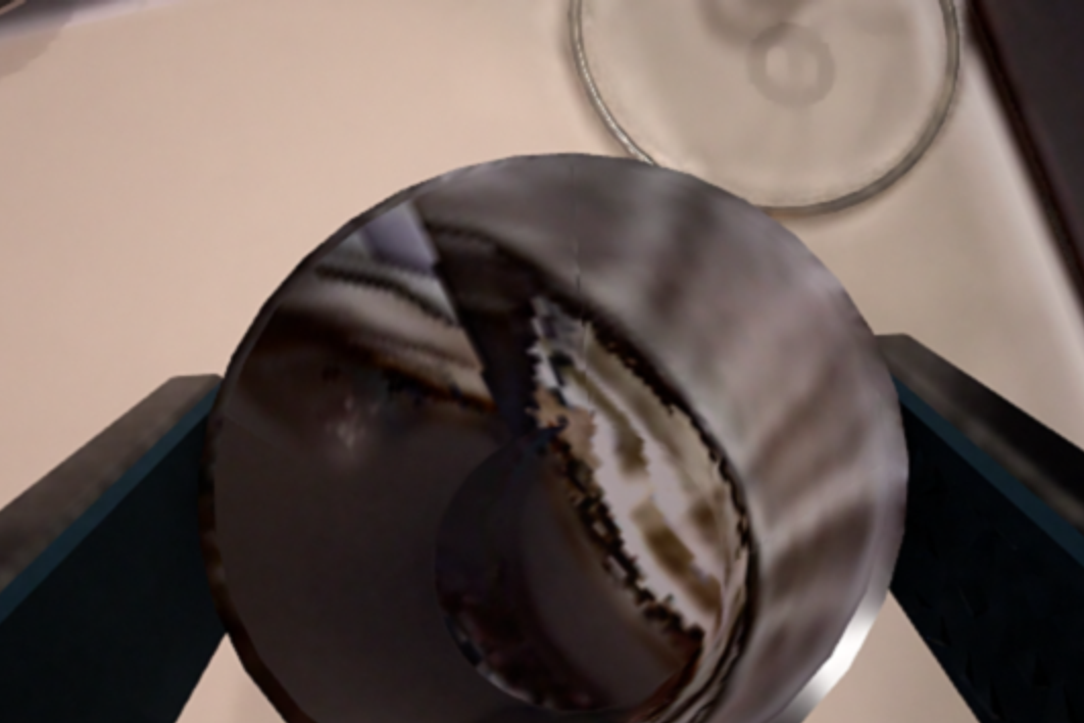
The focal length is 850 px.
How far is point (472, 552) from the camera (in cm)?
11.9
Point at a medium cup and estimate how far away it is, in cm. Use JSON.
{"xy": [613, 444], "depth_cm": 12.4}
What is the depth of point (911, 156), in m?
0.19
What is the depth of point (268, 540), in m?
0.08
